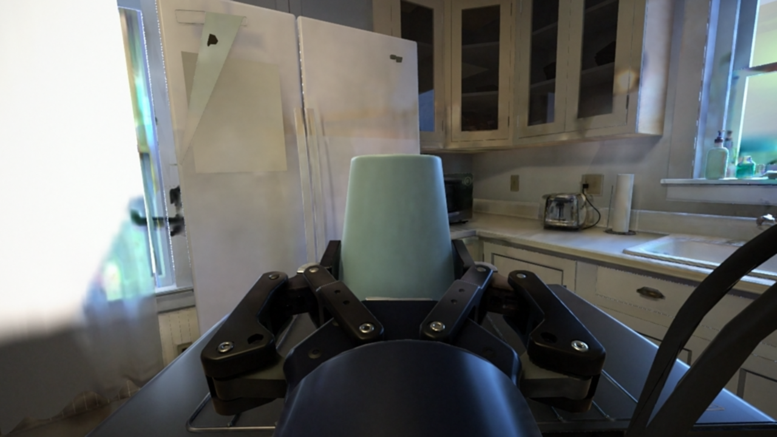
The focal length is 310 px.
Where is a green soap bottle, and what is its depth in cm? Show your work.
Position in the image: (715, 161)
Opposite edges: (714, 178), (720, 130)
Span in the image = sqrt((720 - 714)**2 + (178 - 130)**2) = 48 px
Actual span ~ 20.7 cm
Depth = focal length * actual span / span in the image = 310 * 20.7 / 48 = 133.7 cm
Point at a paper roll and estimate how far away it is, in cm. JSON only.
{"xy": [621, 226], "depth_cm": 156.1}
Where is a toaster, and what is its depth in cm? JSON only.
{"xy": [558, 206], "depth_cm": 165.1}
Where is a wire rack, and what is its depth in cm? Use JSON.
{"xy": [267, 428], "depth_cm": 15.7}
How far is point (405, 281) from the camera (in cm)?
16.7
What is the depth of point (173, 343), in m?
1.648
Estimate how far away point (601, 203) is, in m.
1.785
